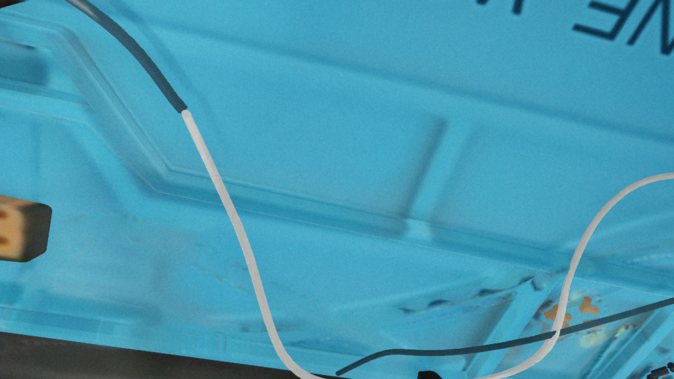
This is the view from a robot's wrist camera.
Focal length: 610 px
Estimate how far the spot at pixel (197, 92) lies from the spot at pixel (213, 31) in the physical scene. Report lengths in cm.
1.3
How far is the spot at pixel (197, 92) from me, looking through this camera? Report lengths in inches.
4.7
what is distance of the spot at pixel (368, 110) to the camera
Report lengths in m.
0.122
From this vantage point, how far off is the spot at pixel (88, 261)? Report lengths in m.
0.143
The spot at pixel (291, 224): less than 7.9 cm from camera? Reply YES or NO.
NO
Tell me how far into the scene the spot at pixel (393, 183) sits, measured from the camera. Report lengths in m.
0.133
